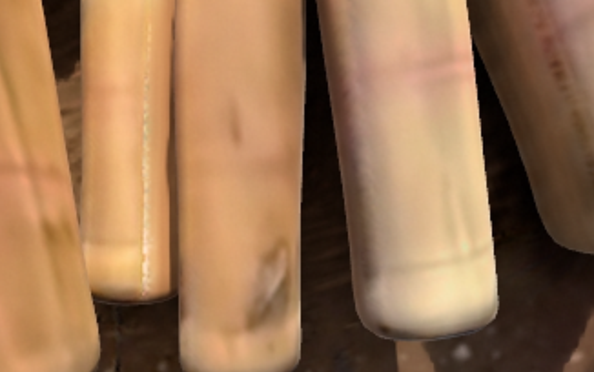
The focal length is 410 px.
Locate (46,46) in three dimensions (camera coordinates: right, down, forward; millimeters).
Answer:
(-51, -28, 80)

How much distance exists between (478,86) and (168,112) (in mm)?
84

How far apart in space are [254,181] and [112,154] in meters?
0.04

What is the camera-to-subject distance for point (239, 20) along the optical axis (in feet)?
0.28

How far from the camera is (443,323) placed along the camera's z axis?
87 millimetres

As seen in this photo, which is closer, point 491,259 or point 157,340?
point 491,259

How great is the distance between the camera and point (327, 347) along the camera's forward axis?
0.13 m

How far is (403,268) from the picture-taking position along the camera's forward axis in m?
0.09

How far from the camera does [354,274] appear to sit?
0.10 metres

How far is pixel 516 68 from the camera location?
99 mm

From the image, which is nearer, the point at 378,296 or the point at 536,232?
the point at 378,296

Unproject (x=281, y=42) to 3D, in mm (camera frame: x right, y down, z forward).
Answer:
(-4, -30, 90)

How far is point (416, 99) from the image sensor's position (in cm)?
8.6

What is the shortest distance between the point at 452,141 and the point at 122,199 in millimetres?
75

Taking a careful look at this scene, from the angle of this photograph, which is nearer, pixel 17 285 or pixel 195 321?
pixel 17 285

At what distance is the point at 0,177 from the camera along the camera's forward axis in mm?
65

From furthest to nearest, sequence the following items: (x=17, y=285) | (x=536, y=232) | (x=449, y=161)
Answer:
(x=536, y=232), (x=449, y=161), (x=17, y=285)

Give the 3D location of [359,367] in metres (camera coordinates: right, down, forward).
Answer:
(0.019, 0.056, 0.127)

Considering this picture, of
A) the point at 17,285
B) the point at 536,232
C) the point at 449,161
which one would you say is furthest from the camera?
the point at 536,232

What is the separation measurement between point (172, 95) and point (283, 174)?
3.5 cm

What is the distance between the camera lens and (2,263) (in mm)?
64

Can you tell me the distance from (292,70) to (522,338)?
0.330 feet
